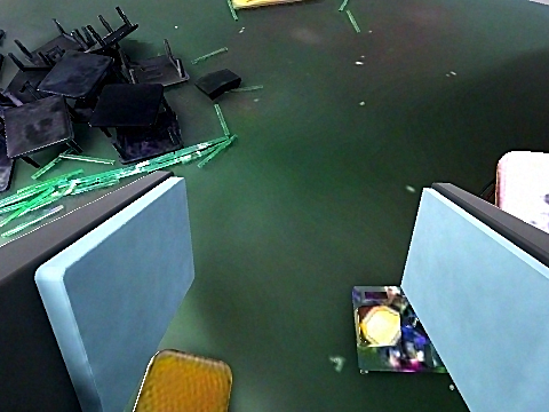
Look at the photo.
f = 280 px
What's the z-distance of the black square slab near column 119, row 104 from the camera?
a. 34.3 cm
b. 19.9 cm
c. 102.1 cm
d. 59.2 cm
b. 19.9 cm

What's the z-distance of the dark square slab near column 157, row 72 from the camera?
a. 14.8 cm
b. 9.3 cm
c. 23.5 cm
c. 23.5 cm

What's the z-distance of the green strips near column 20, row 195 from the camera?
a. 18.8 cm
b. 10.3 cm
a. 18.8 cm

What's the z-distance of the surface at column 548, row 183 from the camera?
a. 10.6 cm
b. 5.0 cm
a. 10.6 cm

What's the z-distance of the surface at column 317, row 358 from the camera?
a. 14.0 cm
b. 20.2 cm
a. 14.0 cm

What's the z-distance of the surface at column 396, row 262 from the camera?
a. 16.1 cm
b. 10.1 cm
a. 16.1 cm

